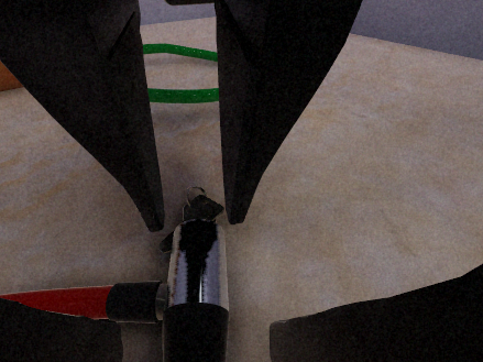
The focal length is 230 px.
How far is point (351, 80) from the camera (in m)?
0.303
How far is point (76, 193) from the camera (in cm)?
15.1
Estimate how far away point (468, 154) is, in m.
0.189
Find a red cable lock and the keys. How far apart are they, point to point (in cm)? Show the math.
Red cable lock: pixel (191, 321), depth: about 7.6 cm
Keys: pixel (193, 209), depth: about 12.3 cm
Difference in the image plane: about 3.5 cm
Depth difference = 12.3 - 7.6 = 4.7 cm
Straight-line distance = sqrt(difference in the image plane^2 + depth difference^2) = sqrt(3.5^2 + 4.7^2) = 5.9 cm
